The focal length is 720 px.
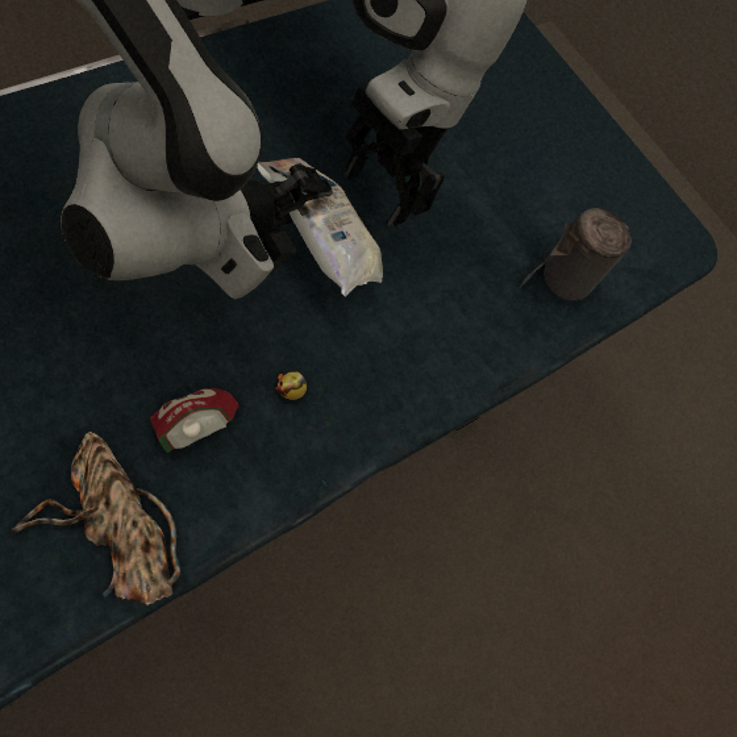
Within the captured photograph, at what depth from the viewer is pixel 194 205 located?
70.4cm

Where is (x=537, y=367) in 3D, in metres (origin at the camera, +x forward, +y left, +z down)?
(1.004, -0.236, -0.001)

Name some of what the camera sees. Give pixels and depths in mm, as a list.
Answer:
- white pouch (346, 253): 880 mm

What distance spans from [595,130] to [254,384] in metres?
0.74

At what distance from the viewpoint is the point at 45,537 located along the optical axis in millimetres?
787

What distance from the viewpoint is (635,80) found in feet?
7.90

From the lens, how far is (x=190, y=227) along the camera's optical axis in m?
0.69

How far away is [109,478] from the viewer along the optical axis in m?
0.79

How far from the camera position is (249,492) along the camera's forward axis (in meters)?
0.85

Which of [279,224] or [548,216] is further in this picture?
[548,216]

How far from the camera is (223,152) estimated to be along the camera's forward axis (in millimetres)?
596

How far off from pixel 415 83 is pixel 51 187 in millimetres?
508

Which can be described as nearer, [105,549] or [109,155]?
[109,155]

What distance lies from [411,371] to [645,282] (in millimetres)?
418

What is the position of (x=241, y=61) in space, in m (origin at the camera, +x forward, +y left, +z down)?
(1.117, 0.199, -0.480)

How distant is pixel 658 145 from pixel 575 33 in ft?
1.64

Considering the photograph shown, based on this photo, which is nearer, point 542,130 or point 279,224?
point 279,224

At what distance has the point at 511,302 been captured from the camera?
1.04 meters
